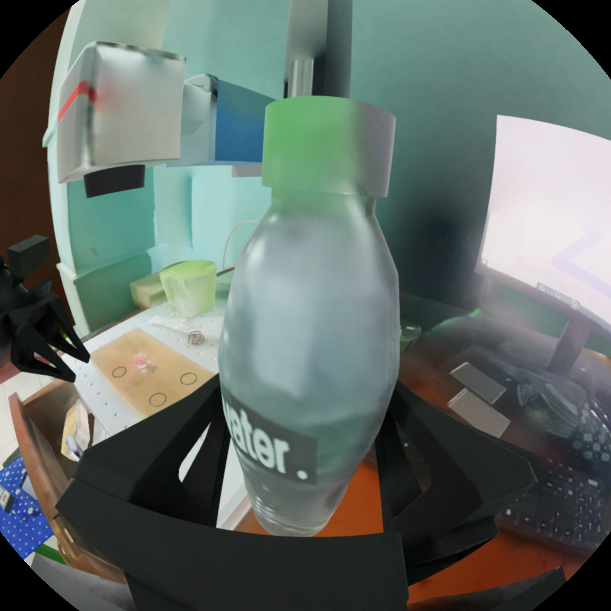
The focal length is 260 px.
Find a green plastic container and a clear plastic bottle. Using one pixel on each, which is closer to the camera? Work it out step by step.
Green plastic container: at (194, 279), depth ≈ 39.2 cm
Clear plastic bottle: at (286, 289), depth ≈ 5.3 cm
Depths: 5.3 < 39.2
Closer: clear plastic bottle
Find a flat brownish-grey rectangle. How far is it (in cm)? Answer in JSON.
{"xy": [469, 406], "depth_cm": 29.7}
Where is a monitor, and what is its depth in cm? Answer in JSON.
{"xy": [561, 221], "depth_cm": 25.4}
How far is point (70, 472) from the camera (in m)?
0.244
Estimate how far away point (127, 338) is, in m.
0.314
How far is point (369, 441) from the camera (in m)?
0.077
